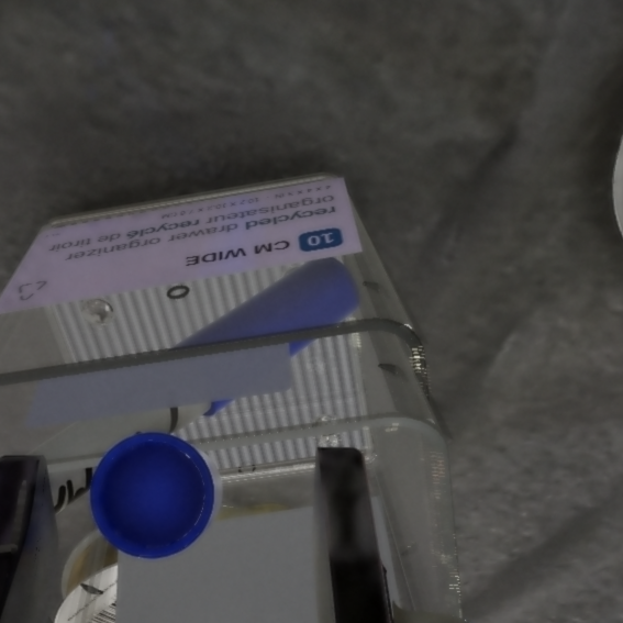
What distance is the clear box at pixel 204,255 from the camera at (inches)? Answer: 8.9 inches
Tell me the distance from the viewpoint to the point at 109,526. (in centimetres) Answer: 12.4 centimetres
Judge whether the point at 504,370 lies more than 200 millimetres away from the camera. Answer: Yes
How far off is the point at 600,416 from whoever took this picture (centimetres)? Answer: 32.0 centimetres
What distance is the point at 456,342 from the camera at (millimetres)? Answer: 297 millimetres
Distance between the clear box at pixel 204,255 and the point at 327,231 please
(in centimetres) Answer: 2.8 centimetres
